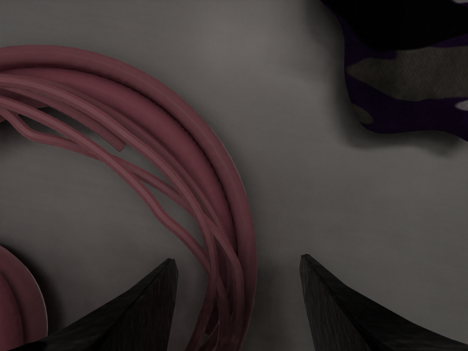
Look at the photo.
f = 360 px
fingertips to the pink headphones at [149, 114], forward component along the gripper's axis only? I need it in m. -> The pink headphones at [149, 114]: 0.037 meters.
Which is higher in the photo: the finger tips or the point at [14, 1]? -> The point at [14, 1] is higher in the photo.
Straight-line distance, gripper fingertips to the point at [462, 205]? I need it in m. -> Roughly 0.116 meters.
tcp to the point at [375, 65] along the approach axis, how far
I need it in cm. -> 5.0 centimeters.
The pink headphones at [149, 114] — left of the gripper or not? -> yep
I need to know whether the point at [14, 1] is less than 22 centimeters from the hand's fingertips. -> yep
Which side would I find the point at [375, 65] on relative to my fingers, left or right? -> Right, as far as I can tell.
